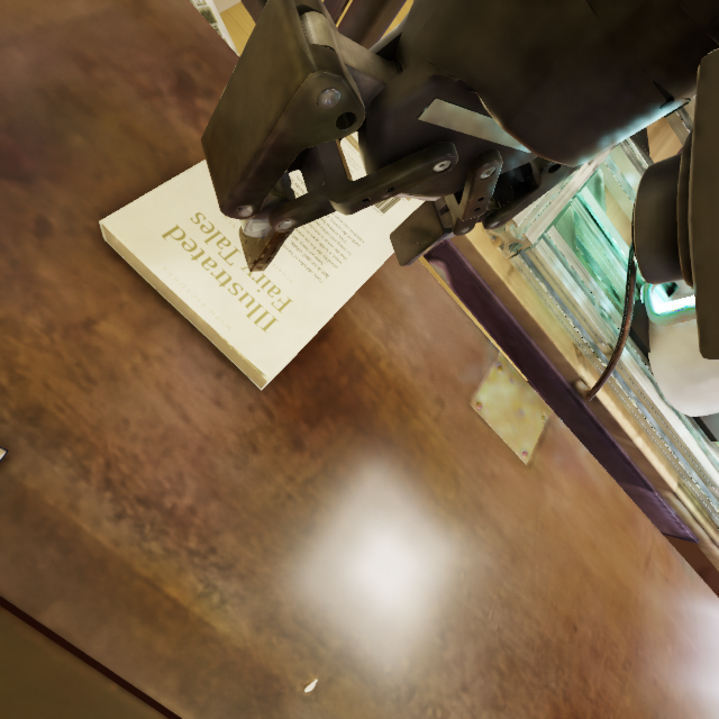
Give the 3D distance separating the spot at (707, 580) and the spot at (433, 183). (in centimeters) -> That's roughly 142.3 cm.
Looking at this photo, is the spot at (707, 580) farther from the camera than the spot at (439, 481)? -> Yes.
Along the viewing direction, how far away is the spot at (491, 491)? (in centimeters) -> The spot at (491, 491) sits about 33.0 cm away.
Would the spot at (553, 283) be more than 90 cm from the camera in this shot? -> No.
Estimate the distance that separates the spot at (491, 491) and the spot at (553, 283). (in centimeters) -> roughly 21.2 cm
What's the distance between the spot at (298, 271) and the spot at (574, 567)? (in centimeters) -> That's roughly 34.5 cm.
